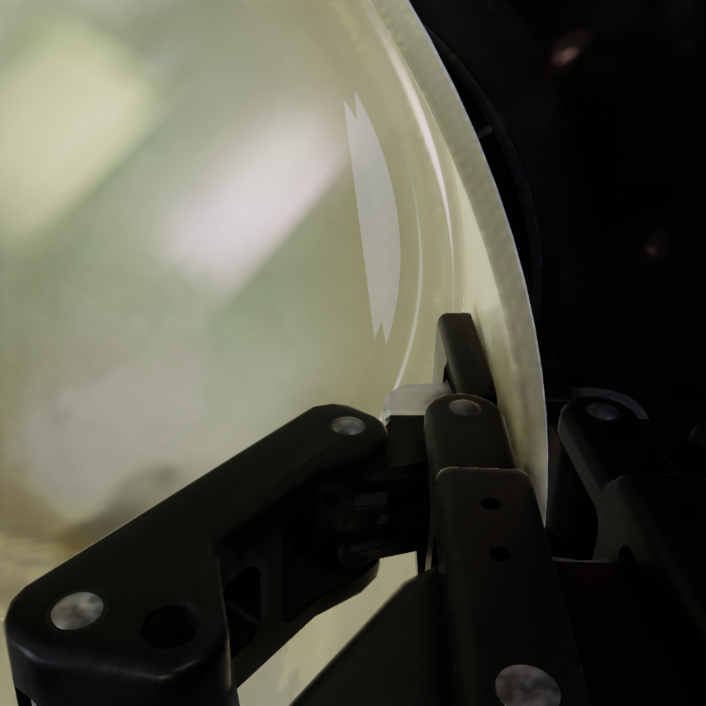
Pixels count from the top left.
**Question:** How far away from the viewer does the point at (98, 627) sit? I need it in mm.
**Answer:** 83 millimetres.

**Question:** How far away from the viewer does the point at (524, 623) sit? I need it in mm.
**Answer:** 80 millimetres.

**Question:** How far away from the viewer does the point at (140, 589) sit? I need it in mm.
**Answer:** 88 millimetres.

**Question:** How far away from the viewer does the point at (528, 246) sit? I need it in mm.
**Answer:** 237 millimetres.

